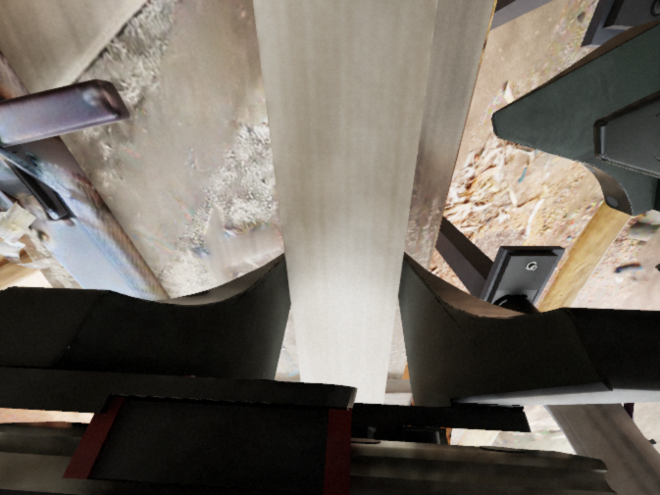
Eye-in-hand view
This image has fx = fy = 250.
camera-to-pixel (648,119) distance ... 6.3 cm
measured depth of pixel (632,81) ... 11.0 cm
pixel (535,294) depth from viewpoint ... 37.6 cm
dist pixel (535,294) to pixel (648,119) ... 41.9 cm
